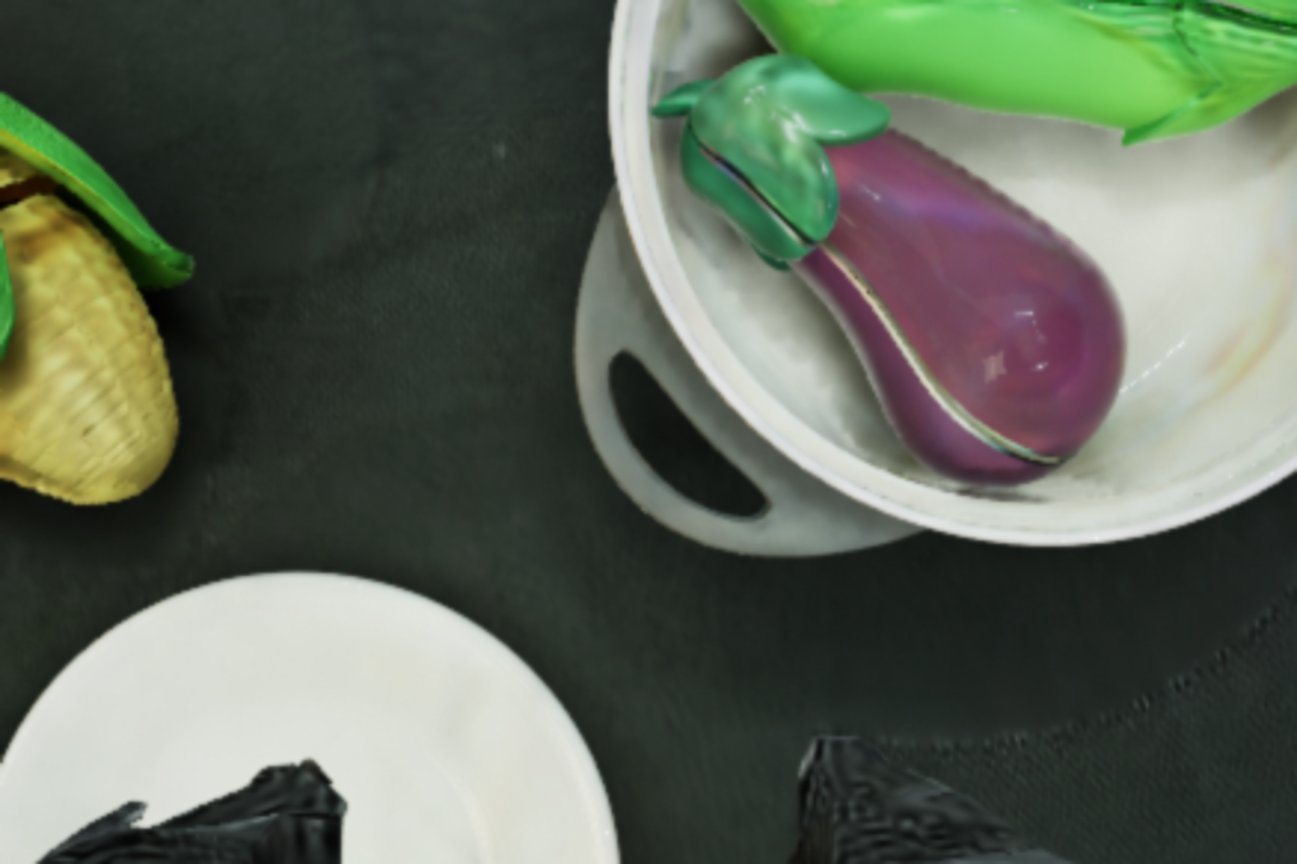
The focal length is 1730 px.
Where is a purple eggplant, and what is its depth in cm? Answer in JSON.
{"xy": [1034, 328], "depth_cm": 24.2}
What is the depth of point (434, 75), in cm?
27.5
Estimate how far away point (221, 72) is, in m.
0.27
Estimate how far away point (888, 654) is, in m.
0.29
